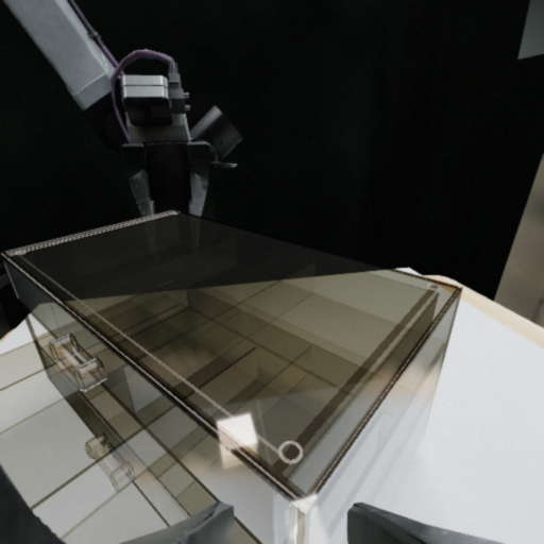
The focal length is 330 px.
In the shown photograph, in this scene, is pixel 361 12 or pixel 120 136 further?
pixel 361 12

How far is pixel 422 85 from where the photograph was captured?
3.588 ft

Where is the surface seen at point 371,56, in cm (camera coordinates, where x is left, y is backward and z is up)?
(-41.7, -140.7, 90.4)

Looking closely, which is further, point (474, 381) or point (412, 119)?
point (412, 119)

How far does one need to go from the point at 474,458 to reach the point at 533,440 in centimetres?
4.7

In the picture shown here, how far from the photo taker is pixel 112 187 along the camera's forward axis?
135.3cm

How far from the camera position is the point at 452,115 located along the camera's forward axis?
100.3cm

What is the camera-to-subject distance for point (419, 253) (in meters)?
1.20

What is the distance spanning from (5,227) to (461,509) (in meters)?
1.72

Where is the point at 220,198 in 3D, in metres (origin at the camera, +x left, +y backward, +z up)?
(0.211, -1.373, 0.303)

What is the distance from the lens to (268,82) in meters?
1.29

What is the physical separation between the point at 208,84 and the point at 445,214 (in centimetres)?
94.9

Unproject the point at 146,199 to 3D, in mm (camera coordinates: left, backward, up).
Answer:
(120, -320, 70)

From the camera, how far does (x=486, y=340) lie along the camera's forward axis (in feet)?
1.06

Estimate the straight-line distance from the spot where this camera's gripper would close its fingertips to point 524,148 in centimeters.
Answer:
101.6

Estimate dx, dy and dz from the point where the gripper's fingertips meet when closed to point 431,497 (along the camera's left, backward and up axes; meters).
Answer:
(-0.083, -0.086, -0.058)

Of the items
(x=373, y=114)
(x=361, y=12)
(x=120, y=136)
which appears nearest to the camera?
(x=120, y=136)

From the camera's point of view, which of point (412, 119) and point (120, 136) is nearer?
point (120, 136)

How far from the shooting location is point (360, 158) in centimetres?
154.6

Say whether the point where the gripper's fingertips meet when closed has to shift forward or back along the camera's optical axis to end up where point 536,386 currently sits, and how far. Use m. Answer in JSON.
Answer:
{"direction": "forward", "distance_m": 0.166}

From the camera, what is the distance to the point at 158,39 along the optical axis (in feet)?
3.95

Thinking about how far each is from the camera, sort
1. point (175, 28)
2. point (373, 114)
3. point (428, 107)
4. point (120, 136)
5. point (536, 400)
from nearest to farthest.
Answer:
point (536, 400), point (120, 136), point (428, 107), point (175, 28), point (373, 114)

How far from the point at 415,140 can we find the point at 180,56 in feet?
2.94

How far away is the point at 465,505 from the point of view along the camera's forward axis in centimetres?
18.0

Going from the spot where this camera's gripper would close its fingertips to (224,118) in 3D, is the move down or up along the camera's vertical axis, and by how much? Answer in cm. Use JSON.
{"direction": "up", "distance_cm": 25.2}

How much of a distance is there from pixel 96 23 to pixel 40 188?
64.5 centimetres

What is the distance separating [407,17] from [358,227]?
0.84 metres
